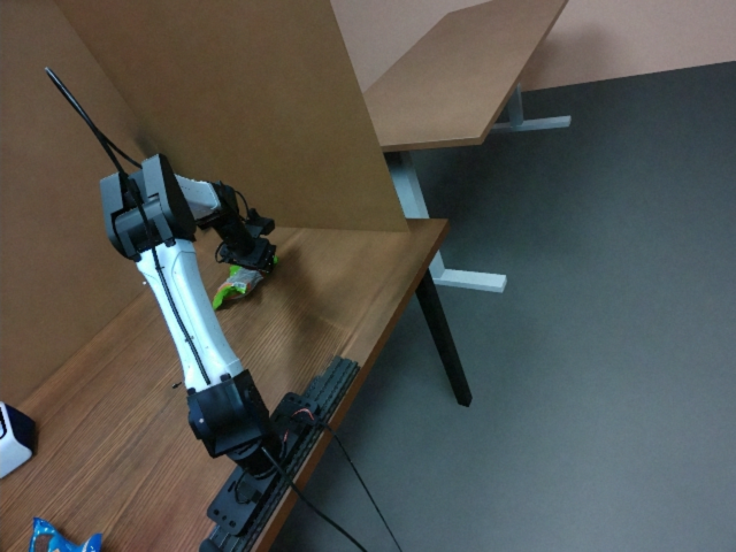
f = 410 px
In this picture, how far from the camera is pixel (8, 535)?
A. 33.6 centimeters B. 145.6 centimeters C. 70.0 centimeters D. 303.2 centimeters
C. 70.0 centimeters
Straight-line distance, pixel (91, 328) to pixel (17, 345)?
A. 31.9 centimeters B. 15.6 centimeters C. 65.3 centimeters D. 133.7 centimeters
B. 15.6 centimeters
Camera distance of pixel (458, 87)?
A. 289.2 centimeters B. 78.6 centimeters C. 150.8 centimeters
C. 150.8 centimeters
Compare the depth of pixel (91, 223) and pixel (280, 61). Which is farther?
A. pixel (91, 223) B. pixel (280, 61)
A. pixel (91, 223)
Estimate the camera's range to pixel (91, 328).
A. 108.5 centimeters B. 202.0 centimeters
A. 108.5 centimeters
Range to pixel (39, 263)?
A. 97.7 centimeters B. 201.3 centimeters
A. 97.7 centimeters
